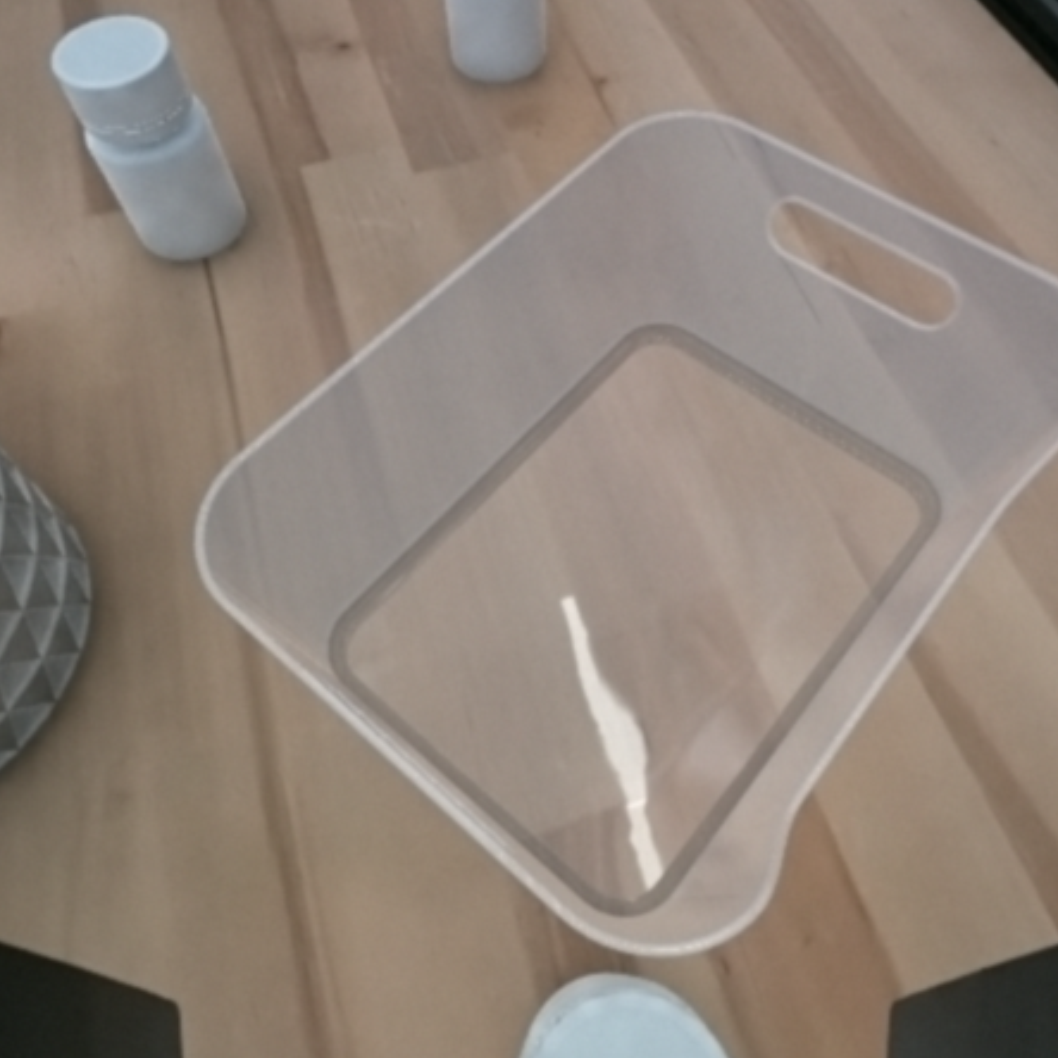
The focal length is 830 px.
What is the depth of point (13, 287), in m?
0.324
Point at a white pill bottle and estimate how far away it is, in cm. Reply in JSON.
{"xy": [187, 218], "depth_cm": 30.9}
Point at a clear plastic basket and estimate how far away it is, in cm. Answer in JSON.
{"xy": [625, 380], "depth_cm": 29.4}
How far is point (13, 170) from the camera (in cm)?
35.4
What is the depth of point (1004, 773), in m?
0.233
